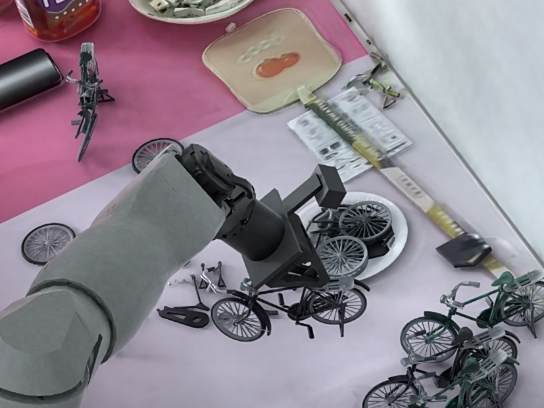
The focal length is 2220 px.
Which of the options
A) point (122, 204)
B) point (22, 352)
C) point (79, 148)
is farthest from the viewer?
point (79, 148)

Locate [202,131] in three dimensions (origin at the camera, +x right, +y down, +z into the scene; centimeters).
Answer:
(-8.8, -9.2, 281.6)

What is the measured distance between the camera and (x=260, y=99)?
111.63 inches

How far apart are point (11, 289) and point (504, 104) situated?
2.145 ft

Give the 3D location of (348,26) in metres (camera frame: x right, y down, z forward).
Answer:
(0.100, -0.232, 2.908)

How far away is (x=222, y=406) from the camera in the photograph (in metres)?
2.486

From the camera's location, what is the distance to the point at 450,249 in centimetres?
257.5

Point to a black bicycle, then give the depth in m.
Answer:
(407, 379), 2.378 m

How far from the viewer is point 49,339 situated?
1888 millimetres

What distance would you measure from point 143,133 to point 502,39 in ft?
2.101

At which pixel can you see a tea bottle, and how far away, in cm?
(58,3), 294.0 cm

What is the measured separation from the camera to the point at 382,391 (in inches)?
94.09

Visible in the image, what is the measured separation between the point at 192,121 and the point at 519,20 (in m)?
0.673

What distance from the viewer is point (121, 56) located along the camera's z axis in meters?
2.950

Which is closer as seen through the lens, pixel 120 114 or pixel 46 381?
pixel 46 381

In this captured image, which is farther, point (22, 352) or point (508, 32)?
point (508, 32)

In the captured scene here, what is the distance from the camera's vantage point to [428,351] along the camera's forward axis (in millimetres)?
2487

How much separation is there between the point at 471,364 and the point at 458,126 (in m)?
0.411

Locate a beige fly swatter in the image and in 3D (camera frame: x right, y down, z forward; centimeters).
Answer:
(281,70), at (1.2, -17.2, 286.7)

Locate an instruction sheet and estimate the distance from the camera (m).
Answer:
[314,132], 2.773 m

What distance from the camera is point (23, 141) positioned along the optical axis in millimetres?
2865

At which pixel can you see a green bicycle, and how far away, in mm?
[485, 322], 2454 mm
